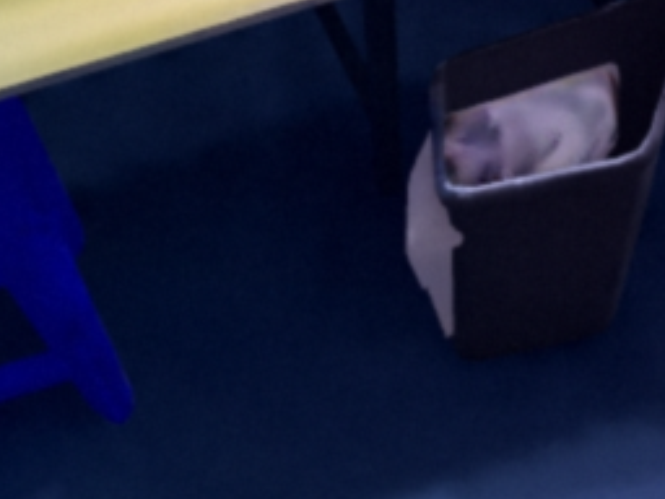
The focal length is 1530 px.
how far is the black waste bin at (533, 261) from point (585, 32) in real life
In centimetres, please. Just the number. 35
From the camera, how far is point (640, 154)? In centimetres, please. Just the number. 207
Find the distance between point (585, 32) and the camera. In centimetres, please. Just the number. 224
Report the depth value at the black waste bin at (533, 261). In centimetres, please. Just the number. 223
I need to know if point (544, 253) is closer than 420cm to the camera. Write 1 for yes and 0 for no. 1
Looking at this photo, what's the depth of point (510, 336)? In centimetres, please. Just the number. 240
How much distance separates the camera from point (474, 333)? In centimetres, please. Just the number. 237
